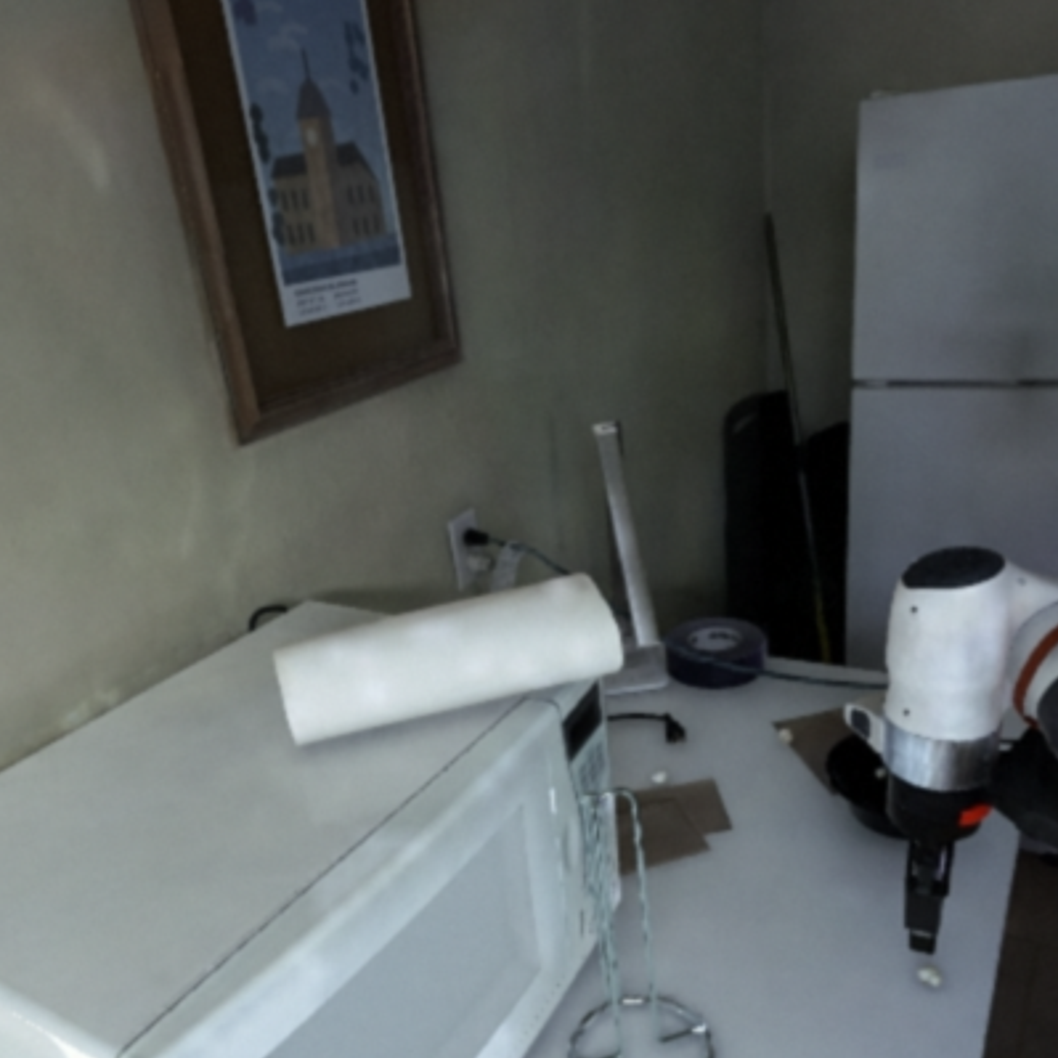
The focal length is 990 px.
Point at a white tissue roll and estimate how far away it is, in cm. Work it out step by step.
Pixel: (518, 624)
Endpoints: (283, 694), (615, 618)
Size in the image = sqrt((615 - 283)**2 + (694 - 618)**2) = 341 px
True size ~ 28.1 cm
Distance = focal length * true size / size in the image = 990 * 28.1 / 341 = 81.6 cm
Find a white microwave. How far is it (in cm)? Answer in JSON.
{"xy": [178, 905], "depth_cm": 65.4}
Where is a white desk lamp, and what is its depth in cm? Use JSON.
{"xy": [645, 669], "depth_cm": 152.2}
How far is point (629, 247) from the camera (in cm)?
192.8
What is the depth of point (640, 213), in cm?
195.4
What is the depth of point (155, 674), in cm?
103.6
